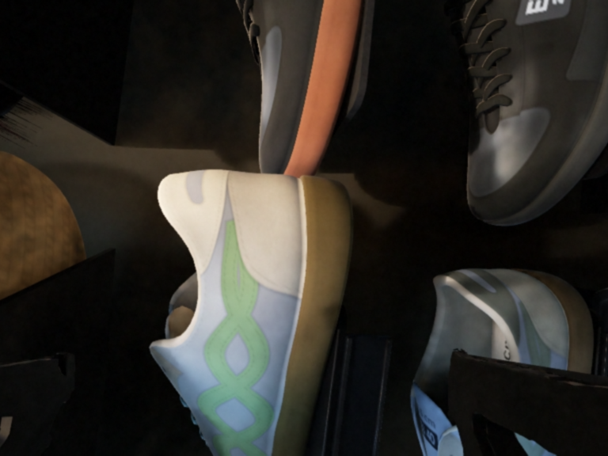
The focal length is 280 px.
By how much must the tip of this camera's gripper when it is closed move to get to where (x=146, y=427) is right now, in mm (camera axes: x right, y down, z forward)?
(-120, 131, 175)

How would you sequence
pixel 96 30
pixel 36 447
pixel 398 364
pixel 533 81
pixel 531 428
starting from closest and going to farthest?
pixel 531 428 < pixel 36 447 < pixel 533 81 < pixel 96 30 < pixel 398 364

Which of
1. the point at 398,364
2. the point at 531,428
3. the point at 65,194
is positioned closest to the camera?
the point at 531,428

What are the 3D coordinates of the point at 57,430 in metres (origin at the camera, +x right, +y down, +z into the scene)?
(-0.148, 0.123, 0.180)

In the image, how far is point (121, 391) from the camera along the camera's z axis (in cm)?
24.1

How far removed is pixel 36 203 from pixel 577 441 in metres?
0.211

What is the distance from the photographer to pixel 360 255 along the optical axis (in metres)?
0.274

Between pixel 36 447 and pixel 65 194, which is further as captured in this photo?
pixel 65 194

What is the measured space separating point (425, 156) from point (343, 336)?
0.748 feet

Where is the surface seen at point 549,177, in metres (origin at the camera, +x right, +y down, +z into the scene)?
(0.159, -0.032, 0.172)

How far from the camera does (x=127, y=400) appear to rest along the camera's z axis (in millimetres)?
241

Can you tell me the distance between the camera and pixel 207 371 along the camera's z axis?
0.132m

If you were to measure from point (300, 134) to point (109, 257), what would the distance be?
172 millimetres

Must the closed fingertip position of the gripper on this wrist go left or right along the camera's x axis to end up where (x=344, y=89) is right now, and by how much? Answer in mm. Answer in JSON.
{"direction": "right", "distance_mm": 33}

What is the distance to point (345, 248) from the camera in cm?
11.8

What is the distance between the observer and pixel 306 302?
12.0 centimetres

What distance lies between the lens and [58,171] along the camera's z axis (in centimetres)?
23.5

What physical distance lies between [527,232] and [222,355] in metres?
0.346

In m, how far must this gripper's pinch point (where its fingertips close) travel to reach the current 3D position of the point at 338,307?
0.061

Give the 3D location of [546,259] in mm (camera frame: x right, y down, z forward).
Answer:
(283, 37, 308)

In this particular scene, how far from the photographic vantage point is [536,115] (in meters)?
0.169

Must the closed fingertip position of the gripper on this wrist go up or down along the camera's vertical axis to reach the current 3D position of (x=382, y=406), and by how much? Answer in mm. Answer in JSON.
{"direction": "down", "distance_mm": 48}

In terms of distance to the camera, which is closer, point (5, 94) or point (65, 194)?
point (5, 94)

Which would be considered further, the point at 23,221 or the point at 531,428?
the point at 23,221

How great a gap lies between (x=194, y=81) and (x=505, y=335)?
297 millimetres

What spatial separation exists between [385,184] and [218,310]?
0.214m

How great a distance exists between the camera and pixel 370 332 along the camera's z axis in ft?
0.901
